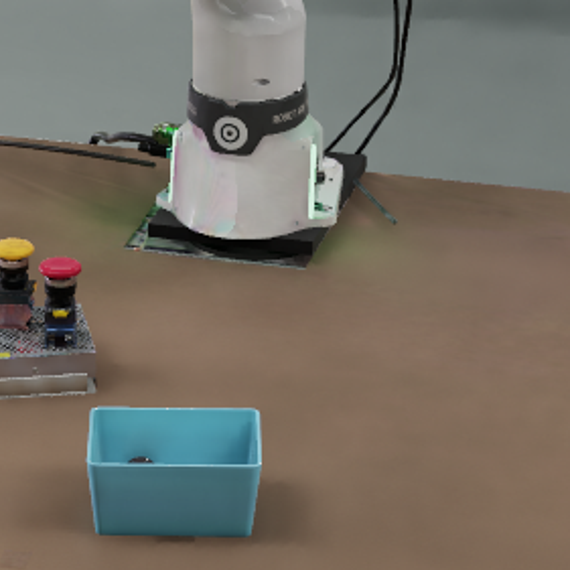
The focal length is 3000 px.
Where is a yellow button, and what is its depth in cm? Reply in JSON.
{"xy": [17, 297], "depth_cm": 277.0}
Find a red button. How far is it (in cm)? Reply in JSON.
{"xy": [59, 307], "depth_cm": 273.2}
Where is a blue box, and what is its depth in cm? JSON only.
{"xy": [214, 453], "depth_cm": 257.0}
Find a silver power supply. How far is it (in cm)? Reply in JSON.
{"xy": [7, 362], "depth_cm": 273.5}
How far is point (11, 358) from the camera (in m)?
2.733
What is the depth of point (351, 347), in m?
2.817
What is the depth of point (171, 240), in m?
3.065
